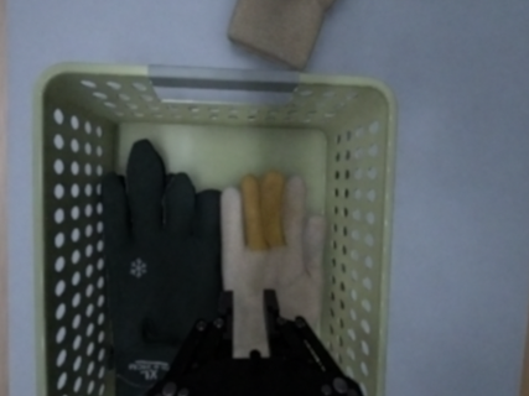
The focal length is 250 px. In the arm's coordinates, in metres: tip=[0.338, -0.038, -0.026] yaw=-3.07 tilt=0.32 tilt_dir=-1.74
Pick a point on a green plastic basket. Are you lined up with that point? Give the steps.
Green plastic basket: at (274, 140)
Where the gripper would land: (244, 282)
Offset right in the picture ≈ 0.033 m
Offset up in the picture ≈ 0.114 m
Picture right, in the arm's axes = (cos(yaw), sin(yaw)) = (cos(-3.07), sin(-3.07)) = (-0.997, -0.072)
Picture up, in the arm's axes = (-sin(yaw), cos(yaw)) = (0.072, -0.997)
Move = offset right × picture right + offset up × picture up = 0.033 × (-0.997, -0.072) + 0.114 × (0.072, -0.997) = (-0.025, -0.116) m
Goal = tip + move = (0.338, -0.038) + (-0.025, -0.116) = (0.313, -0.154) m
Length of the move = √((-0.025)² + (-0.116)²) = 0.119 m
Lined up (within 0.02 m)? 0.119 ≥ 0.02, so no
